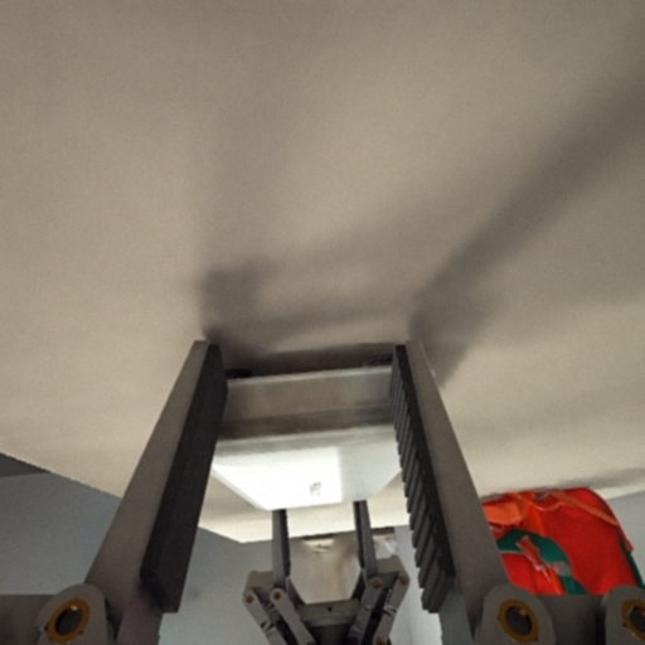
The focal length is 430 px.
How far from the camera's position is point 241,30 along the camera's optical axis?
5.9 cm

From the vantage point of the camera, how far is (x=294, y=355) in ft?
0.496

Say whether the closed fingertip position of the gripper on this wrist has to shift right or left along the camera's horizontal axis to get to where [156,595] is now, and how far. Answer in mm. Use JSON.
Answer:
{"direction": "left", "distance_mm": 28}

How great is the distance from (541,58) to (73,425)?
207mm

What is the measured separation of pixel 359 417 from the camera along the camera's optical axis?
0.452 ft

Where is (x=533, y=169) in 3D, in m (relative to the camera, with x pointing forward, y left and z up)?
(0.087, -0.042, 0.031)

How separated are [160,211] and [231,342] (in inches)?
2.30

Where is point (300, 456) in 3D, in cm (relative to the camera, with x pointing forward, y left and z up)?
(14.5, 0.7, -4.5)

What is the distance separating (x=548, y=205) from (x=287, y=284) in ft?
0.208

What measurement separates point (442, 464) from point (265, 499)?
169 mm

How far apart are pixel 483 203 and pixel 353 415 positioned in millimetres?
75

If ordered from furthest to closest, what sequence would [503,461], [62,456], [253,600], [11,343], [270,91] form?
[503,461]
[253,600]
[62,456]
[11,343]
[270,91]

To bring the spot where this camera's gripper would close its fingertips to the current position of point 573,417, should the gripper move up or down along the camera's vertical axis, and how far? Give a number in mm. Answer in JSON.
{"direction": "down", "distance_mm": 47}

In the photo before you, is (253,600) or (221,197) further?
(253,600)

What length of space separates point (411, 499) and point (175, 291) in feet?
0.253

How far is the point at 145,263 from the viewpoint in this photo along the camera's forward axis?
0.100 m

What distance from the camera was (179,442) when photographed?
0.328ft

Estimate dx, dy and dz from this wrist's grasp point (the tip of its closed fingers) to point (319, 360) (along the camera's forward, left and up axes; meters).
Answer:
(0.021, -0.003, -0.002)

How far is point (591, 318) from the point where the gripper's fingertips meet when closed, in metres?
0.098

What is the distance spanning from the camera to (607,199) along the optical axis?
97 millimetres

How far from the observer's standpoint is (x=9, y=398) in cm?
15.8

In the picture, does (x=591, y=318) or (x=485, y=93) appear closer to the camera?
(x=485, y=93)

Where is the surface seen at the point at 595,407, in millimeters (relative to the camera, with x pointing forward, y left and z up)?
(254, -159, -50)

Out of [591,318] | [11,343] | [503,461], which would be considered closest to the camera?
[11,343]

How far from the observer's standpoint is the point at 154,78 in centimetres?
6.4

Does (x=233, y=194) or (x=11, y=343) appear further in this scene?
(x=11, y=343)

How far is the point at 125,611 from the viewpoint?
0.073m
